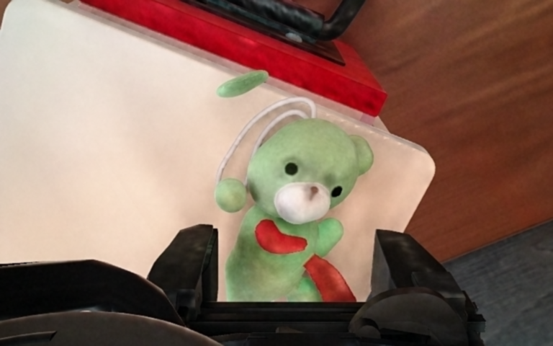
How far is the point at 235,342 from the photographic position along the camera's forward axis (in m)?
0.144

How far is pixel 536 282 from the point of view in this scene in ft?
1.071

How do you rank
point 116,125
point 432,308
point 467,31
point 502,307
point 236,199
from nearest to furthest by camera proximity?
point 432,308, point 236,199, point 116,125, point 467,31, point 502,307

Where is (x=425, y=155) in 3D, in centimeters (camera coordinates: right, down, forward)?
(5.3, -0.6, 21.6)

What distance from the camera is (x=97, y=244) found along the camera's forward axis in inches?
8.85

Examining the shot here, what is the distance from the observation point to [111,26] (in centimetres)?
19.6

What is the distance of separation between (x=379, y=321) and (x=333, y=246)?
58 mm

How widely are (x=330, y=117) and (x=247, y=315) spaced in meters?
0.077

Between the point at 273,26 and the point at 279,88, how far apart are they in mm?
39

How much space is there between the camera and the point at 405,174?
0.218m

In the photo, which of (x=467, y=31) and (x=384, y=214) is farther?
(x=467, y=31)

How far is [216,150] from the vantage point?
0.696ft

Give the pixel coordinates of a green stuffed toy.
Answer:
(320, 172)

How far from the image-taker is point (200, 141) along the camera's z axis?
21.1cm

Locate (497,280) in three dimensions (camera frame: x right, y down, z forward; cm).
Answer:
(12.3, 6.0, 34.2)

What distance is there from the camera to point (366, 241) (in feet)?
0.749

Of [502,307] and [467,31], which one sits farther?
[502,307]

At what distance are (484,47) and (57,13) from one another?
20.3 centimetres
